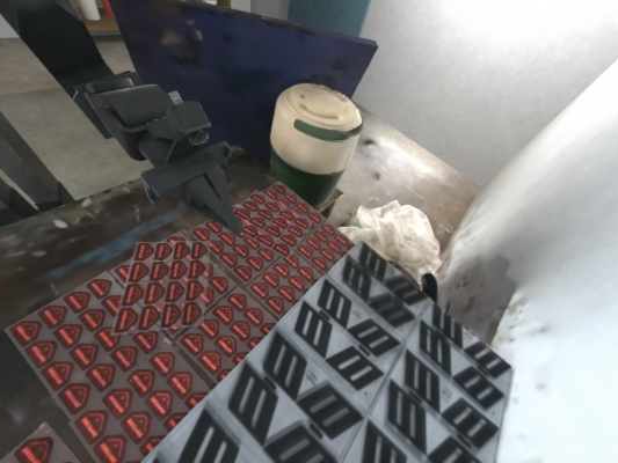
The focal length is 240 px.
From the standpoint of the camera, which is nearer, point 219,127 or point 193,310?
point 193,310

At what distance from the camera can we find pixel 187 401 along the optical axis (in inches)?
13.51

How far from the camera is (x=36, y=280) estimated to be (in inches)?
15.67

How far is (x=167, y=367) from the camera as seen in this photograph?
0.36m

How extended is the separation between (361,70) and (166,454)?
3.246 ft

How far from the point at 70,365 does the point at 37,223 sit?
0.26 meters

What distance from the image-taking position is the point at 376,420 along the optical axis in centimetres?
35.9

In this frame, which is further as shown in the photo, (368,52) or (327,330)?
(368,52)

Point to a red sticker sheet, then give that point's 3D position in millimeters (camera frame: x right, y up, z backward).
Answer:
(175, 298), at (-218, -112, -416)

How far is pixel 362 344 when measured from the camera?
0.42m

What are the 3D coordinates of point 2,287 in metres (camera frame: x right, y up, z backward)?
(-0.444, -0.083, -0.385)

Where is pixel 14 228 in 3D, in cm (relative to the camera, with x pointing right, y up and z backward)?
(-48.7, 0.4, -43.7)

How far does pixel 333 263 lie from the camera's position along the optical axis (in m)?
0.52

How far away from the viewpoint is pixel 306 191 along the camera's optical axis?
32.54 inches

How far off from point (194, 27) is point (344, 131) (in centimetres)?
42.8

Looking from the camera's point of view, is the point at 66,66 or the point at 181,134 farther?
the point at 66,66

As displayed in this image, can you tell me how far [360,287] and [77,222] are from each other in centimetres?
54.1

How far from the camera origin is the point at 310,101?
68.4 centimetres
